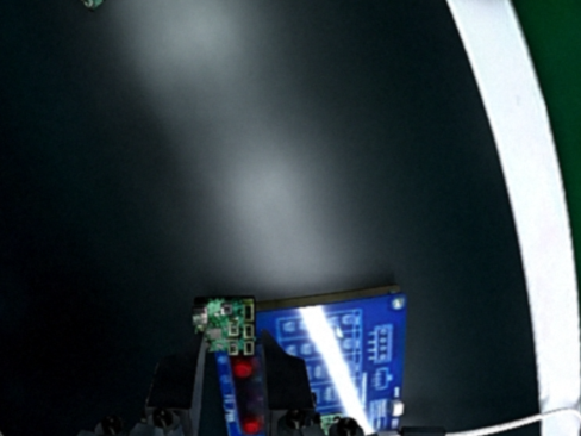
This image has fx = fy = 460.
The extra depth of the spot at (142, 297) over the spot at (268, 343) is 8.0 cm.
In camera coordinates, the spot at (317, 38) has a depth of 20.9 cm.
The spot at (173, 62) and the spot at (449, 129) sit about 14.5 cm from each other.
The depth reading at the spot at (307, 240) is 23.6 cm.
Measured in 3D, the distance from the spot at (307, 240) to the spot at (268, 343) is 8.8 cm.
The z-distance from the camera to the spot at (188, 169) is 22.0 cm.
